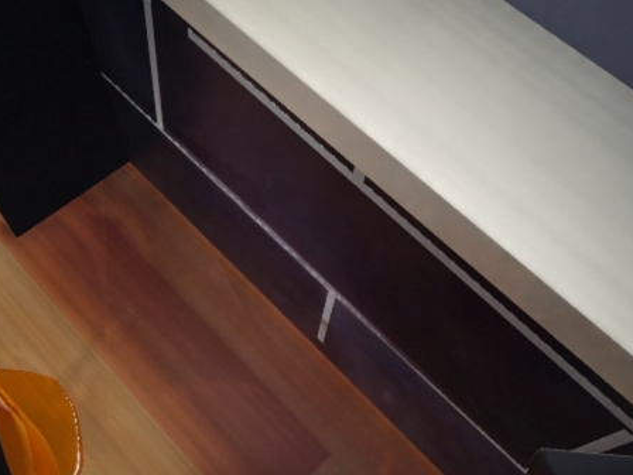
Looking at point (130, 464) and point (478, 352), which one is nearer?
point (478, 352)

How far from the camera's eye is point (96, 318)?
0.196 meters

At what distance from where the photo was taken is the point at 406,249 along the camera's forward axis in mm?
115

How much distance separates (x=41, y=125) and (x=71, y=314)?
0.191 feet

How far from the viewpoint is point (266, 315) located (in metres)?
0.201

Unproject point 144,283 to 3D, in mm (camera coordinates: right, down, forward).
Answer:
(-55, 15, 202)

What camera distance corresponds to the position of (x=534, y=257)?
0.291 feet

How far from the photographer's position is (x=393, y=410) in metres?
0.180

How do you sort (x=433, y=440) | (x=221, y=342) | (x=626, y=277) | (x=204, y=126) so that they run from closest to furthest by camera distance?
(x=626, y=277)
(x=204, y=126)
(x=433, y=440)
(x=221, y=342)

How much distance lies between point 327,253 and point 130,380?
0.082 m

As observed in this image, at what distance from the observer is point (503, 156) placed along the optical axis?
0.096m

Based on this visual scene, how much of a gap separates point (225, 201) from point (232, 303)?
0.042m

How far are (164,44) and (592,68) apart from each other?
86mm

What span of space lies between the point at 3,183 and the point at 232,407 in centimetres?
9.4

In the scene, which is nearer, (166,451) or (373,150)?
(373,150)

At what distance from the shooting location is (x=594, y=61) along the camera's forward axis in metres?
0.107

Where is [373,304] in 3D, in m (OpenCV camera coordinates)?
(0.013, 0.015, 0.142)

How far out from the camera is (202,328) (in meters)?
0.197

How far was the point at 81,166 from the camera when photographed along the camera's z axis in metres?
0.204

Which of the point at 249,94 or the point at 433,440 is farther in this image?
the point at 433,440

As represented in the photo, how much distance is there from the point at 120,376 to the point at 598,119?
0.485 feet

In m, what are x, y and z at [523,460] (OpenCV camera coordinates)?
(0.044, 0.047, 0.136)

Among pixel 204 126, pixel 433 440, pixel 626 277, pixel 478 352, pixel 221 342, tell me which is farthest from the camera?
pixel 221 342
